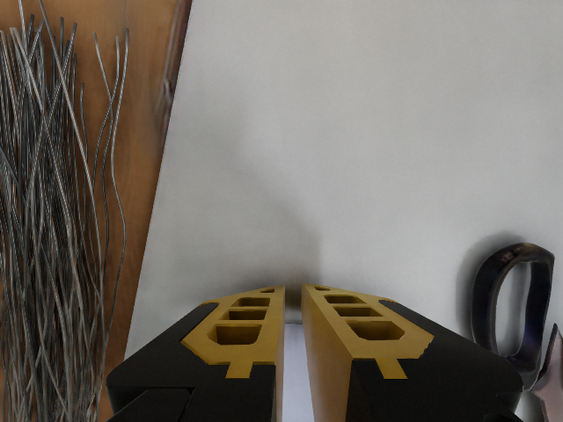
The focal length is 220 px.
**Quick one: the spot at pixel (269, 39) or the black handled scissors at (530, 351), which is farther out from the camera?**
As for the black handled scissors at (530, 351) and the spot at pixel (269, 39), the farther away is the black handled scissors at (530, 351).

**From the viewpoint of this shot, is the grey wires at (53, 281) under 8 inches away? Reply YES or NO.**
YES

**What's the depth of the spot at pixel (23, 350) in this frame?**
Looking through the camera, the spot at pixel (23, 350) is about 4.4 inches away.

